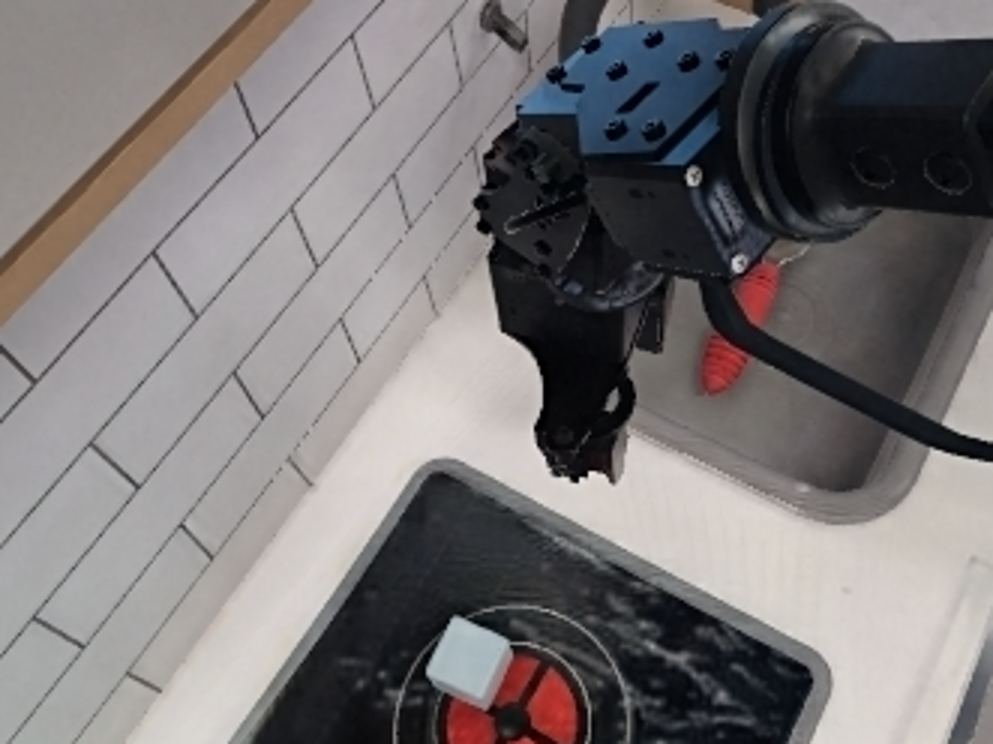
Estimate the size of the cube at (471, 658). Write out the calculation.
Actual size ≈ 2.6 cm
Edge pixels: (453, 695), (486, 630)
Size in the image = √((486 - 453)² + (695 - 630)²) = 73 px
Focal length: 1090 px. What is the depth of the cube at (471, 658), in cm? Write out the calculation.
Distance from the camera = focal length · actual size / size in the image = 1090 · 2.6 / 73 = 38.8 cm
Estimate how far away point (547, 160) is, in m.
0.27
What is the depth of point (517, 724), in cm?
42.3
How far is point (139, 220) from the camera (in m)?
0.31
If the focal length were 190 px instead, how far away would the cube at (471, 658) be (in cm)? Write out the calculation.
Distance from the camera = focal length · actual size / size in the image = 190 · 2.6 / 73 = 6.8 cm
